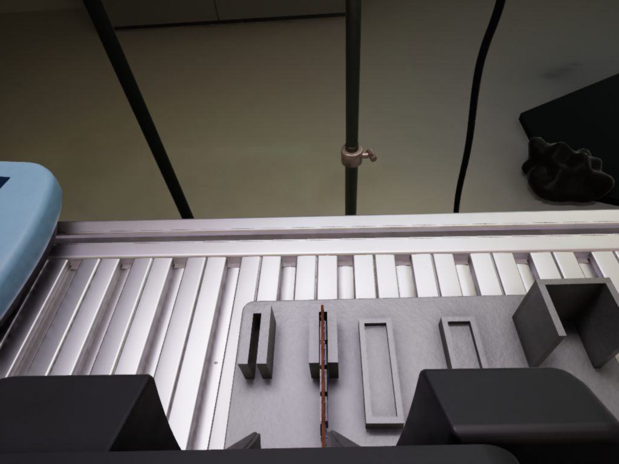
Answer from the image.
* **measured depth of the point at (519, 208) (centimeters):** 138.5
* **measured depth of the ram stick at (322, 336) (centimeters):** 20.8
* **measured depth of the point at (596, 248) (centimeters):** 27.6
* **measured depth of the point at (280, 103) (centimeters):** 191.1
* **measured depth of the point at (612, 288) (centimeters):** 20.4
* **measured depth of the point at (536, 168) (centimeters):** 139.1
